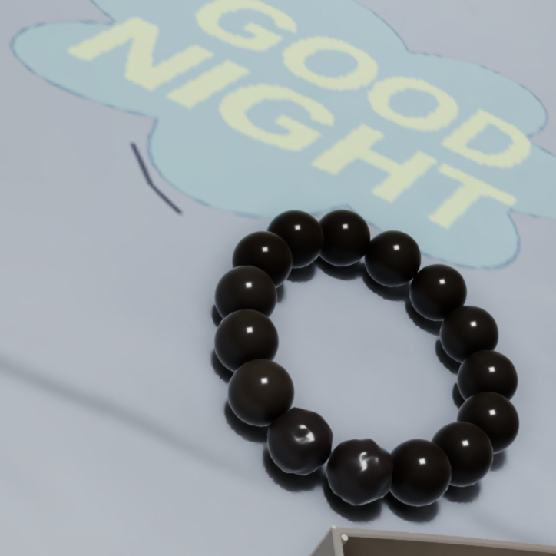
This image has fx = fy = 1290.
the large black bead bracelet @ <459, 448> distance from viewpoint: 301 millimetres.
viewer distance to pixel <33, 317>: 297 millimetres.
measured depth of pixel <72, 334>: 298 millimetres.
camera range to pixel <145, 534>: 269 millimetres.
measured depth of pixel <473, 521>: 307 millimetres.
true distance the large black bead bracelet @ <459, 448> to pixel <182, 358>: 69 millimetres.
distance from camera to pixel <114, 280>: 315 millimetres.
estimated 3D distance, pixel <72, 334> to pixel <145, 534>: 54 millimetres.
